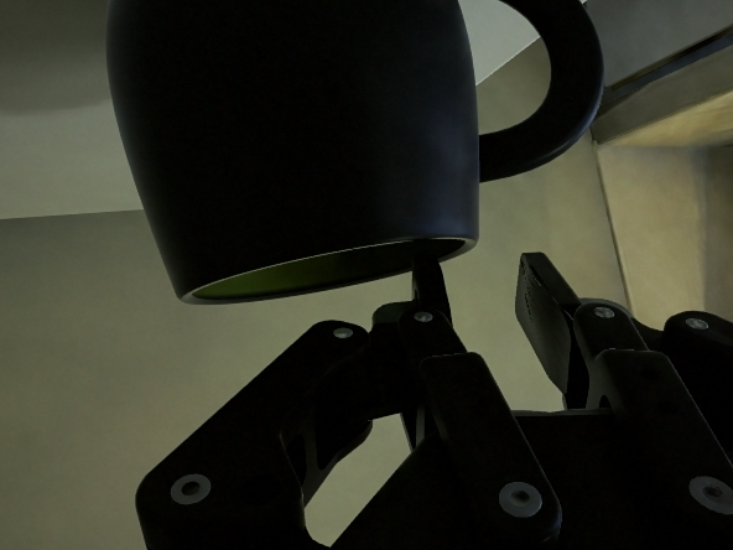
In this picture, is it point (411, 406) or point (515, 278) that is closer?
point (411, 406)

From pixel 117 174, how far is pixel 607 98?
89.4cm

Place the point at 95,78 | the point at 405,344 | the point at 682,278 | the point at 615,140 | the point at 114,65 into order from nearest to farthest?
the point at 405,344 → the point at 114,65 → the point at 95,78 → the point at 615,140 → the point at 682,278

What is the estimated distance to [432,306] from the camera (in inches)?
5.33

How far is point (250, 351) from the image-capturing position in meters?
0.60

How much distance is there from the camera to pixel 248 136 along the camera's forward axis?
12.2 centimetres

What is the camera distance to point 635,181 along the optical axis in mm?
1004

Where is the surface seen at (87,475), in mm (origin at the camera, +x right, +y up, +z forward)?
(-251, -180, 509)

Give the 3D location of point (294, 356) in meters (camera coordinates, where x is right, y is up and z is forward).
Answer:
(-0.015, -0.016, 0.113)

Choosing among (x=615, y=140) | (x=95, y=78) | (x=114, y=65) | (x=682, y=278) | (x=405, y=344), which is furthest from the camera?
(x=682, y=278)

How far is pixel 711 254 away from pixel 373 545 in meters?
1.23

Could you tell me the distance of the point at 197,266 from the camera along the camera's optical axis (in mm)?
134

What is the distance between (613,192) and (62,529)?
3.012 feet

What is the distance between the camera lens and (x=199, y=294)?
0.555ft

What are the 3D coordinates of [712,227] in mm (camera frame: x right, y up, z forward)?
(702, 97, 1113)

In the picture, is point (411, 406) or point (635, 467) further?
point (411, 406)

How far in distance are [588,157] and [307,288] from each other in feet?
2.89

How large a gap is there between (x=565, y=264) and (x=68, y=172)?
0.73m

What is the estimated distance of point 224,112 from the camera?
0.12 metres

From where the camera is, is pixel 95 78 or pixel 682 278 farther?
pixel 682 278

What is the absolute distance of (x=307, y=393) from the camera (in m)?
0.10

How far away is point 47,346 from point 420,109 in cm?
49.6

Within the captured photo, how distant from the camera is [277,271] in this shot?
0.666ft
